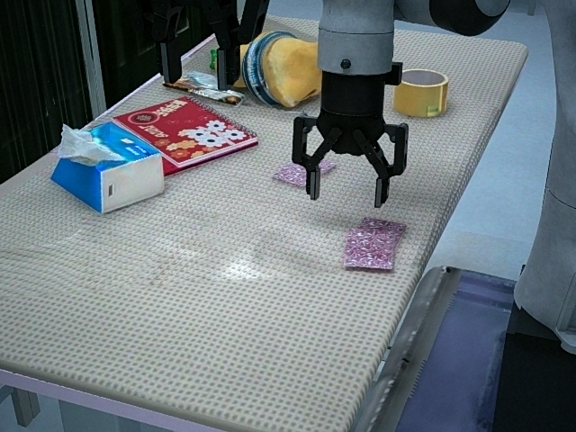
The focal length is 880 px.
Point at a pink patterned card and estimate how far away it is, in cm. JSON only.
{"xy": [369, 249], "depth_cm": 106.1}
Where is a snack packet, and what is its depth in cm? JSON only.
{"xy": [191, 82], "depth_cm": 151.8}
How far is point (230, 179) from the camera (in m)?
1.235
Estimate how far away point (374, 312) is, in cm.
96.1
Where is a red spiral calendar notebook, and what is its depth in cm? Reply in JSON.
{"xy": [199, 126], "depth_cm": 136.0}
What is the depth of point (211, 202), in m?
1.177
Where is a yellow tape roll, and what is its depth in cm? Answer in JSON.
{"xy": [427, 96], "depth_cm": 139.4}
